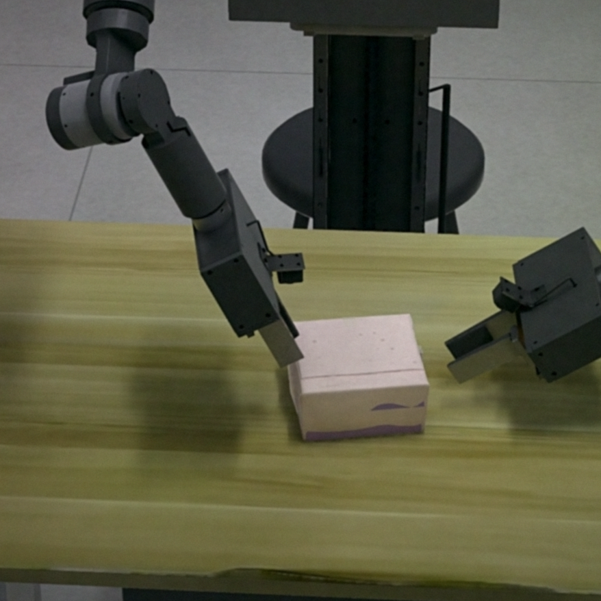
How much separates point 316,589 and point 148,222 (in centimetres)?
197.9

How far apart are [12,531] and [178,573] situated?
0.553 ft

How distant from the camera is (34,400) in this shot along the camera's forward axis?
7.564ft

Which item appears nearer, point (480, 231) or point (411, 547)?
point (411, 547)

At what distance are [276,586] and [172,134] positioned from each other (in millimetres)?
421

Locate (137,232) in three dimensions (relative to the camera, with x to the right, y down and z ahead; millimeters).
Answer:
(-183, -76, 2571)

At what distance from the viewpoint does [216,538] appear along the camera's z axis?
2125mm

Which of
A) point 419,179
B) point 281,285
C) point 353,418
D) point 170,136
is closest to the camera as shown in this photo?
point 170,136

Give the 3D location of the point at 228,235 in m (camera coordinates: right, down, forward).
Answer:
(-0.066, -0.060, 2.115)

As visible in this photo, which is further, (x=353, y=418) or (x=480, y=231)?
(x=480, y=231)

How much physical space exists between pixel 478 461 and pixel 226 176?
14.43 inches

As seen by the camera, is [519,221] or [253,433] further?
[519,221]

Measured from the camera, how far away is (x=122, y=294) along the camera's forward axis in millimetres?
2466

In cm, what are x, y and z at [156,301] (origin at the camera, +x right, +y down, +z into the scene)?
(-15.4, 0.1, 245.4)

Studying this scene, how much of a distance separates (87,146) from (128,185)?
2.00 meters

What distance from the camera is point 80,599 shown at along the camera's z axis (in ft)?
10.41

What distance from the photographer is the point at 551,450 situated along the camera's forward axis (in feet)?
7.33

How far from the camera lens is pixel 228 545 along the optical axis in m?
2.12

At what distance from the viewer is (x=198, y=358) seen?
236.6 centimetres

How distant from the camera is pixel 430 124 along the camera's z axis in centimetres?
334.1

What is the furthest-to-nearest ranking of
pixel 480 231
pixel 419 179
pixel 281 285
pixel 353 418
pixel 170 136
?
1. pixel 480 231
2. pixel 419 179
3. pixel 281 285
4. pixel 353 418
5. pixel 170 136

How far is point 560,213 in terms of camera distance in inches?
158.05

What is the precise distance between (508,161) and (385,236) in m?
1.64
